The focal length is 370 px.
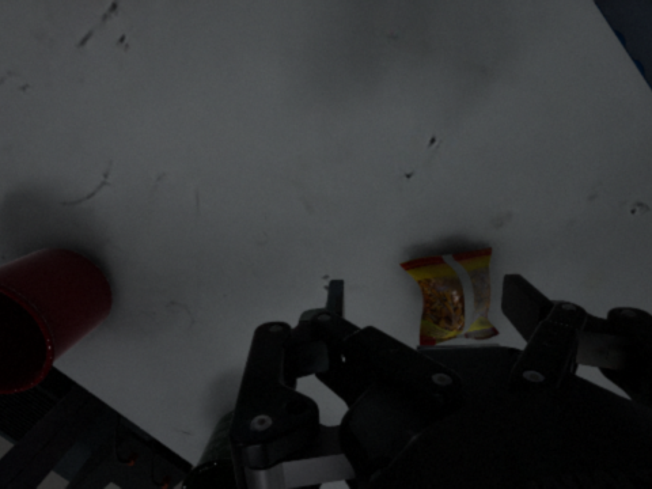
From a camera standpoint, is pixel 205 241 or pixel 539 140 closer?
pixel 539 140

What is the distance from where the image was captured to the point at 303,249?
0.350 m

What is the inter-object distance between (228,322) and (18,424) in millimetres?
919

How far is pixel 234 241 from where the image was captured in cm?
35.2

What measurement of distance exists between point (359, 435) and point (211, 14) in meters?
0.319

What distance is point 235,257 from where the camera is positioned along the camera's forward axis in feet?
1.172

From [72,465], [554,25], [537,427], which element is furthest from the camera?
[72,465]

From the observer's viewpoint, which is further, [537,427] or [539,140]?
[539,140]

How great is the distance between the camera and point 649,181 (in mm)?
311

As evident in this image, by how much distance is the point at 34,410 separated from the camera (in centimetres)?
92.2

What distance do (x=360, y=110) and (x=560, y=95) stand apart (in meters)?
0.165

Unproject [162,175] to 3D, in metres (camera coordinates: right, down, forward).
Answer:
(-0.144, -0.061, 0.337)

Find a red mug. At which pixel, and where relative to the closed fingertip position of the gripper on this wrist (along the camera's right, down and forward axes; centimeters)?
[67, 292], offset (-26.7, 1.8, 11.9)

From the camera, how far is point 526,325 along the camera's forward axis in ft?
0.533

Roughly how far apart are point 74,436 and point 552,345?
93.8 cm

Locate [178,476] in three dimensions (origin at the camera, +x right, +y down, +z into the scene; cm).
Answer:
(-32.5, 51.4, 84.1)

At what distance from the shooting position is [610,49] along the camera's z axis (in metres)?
0.283

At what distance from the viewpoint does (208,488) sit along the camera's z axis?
1.256 ft
